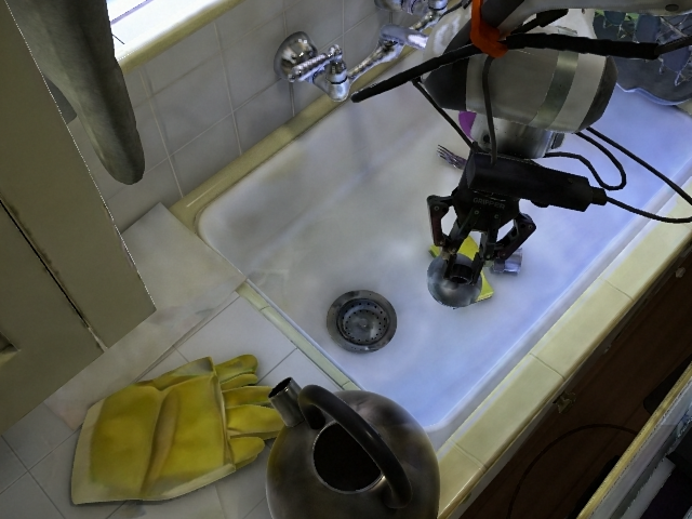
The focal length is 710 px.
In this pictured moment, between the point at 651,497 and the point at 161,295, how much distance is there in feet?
2.103

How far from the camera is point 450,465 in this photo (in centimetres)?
82.6

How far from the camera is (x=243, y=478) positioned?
2.701 ft

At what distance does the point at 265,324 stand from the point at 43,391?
43.6 centimetres

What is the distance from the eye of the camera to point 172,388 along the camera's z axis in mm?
830

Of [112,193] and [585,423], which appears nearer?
[112,193]

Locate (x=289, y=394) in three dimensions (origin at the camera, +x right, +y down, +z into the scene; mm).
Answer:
(-59, 140, 734)

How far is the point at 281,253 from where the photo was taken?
1.187 meters

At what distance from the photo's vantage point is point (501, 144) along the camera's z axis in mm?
771

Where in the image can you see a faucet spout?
[418,38]

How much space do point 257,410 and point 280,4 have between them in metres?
0.521

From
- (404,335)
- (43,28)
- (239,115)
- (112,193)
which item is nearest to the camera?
(43,28)

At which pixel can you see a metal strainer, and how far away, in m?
[364,328], 1.151 m

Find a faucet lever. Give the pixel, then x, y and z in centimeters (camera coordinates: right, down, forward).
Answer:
(322, 60), at (-3.0, -25.7, 91.1)

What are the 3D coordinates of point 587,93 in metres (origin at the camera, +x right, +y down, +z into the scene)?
(0.222, -0.152, 0.648)

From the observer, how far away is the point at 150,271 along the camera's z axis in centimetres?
96.0

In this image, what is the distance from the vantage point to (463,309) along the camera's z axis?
3.746ft

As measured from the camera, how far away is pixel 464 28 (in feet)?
1.974

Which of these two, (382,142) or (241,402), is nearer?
(241,402)

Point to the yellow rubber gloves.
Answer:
[151,433]

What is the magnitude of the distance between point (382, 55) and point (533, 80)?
0.387 meters
